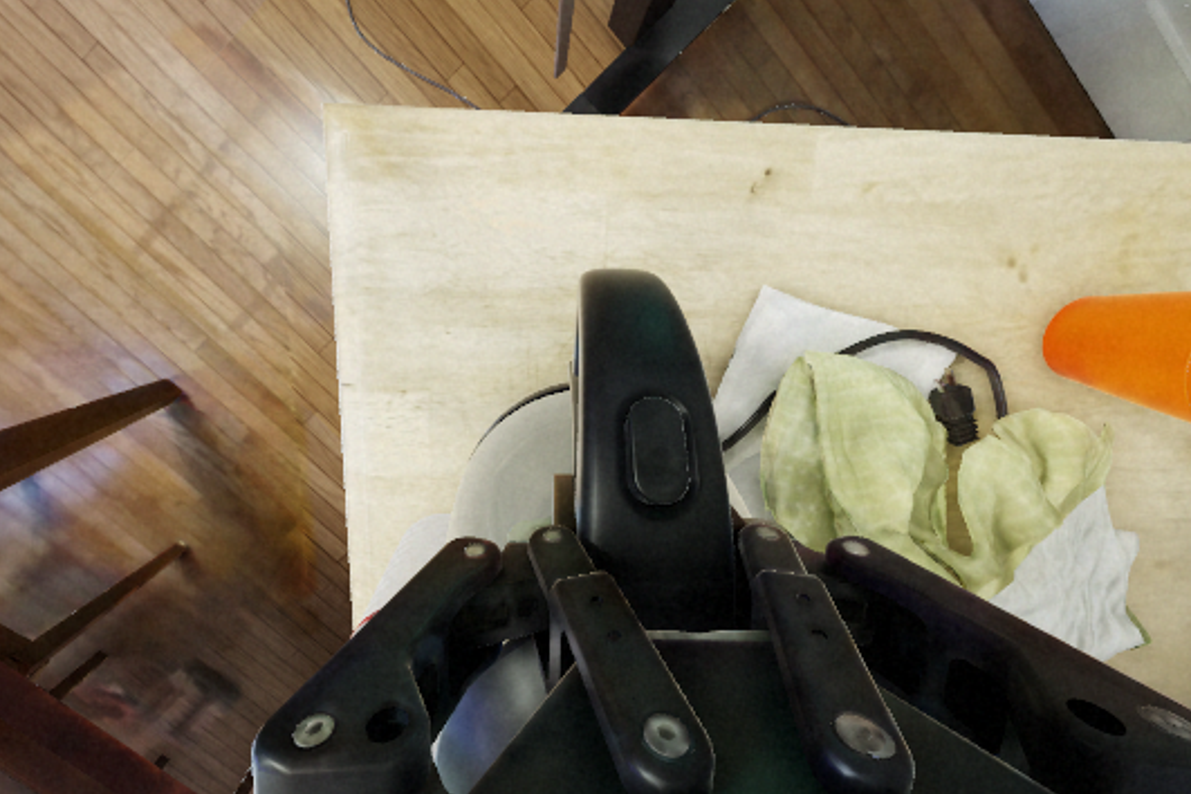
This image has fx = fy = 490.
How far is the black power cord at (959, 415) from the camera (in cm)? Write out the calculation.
Real size ≈ 4.2 cm
Edge pixels: (943, 381), (971, 441)
Size in pixels = √((971 - 943)² + (441 - 381)²) = 66 px
Distance = focal length · real size / size in pixels = 490 · 4.2 / 66 = 31.2 cm
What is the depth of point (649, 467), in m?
0.120
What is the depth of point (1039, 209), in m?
0.310
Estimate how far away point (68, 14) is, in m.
1.070
